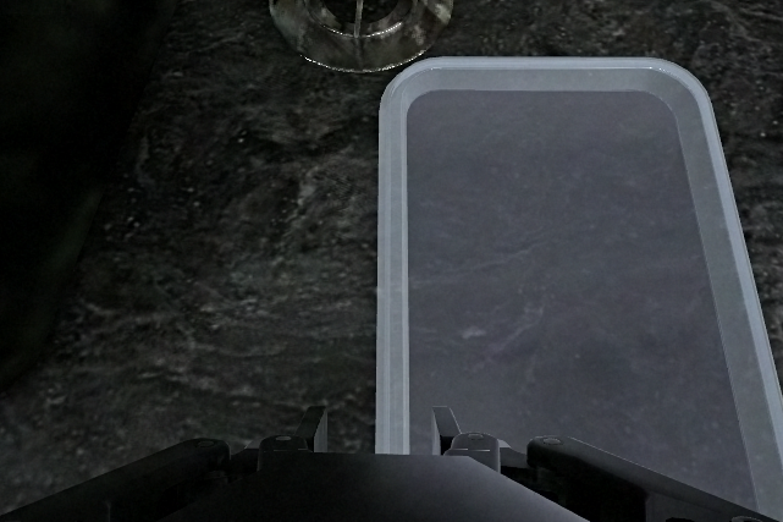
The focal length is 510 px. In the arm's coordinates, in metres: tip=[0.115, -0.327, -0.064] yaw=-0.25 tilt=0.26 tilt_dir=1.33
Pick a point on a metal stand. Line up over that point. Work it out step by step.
Metal stand: pixel (415, 20)
Where the gripper would land: (379, 435)
Error right in the image ≈ 0.018 m
Error up in the image ≈ 0.200 m
Image right, in the arm's axes = (cos(yaw), sin(yaw)) = (cos(-0.25), sin(-0.25)) = (0.969, -0.247)
Image up, in the arm's axes = (-sin(yaw), cos(yaw)) = (0.247, 0.969)
Move = error right · image right + error up · image up = 0.018 · (0.969, -0.247) + 0.200 · (0.247, 0.969) = (0.067, 0.189) m
Goal = tip + move = (0.115, -0.327) + (0.067, 0.189) = (0.182, -0.138) m
Length of the move = √(0.067² + 0.189²) = 0.201 m
Lined up to begin with (within 0.02 m)? 0.201 ≥ 0.02, so no
